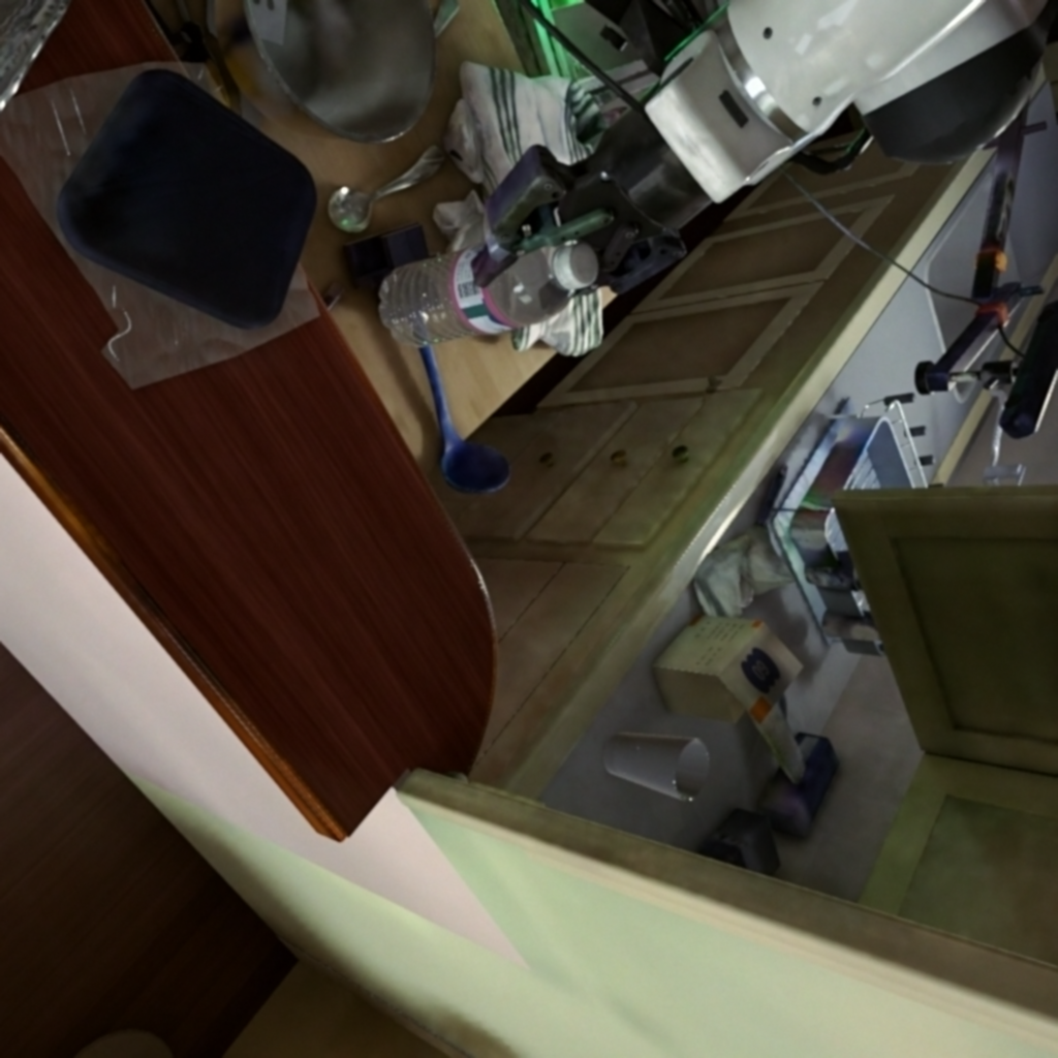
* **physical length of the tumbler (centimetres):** 14.0
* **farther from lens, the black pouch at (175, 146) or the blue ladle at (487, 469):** blue ladle
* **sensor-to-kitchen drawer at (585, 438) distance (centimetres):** 196.7
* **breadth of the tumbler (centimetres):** 7.1
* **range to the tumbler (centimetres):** 128.3
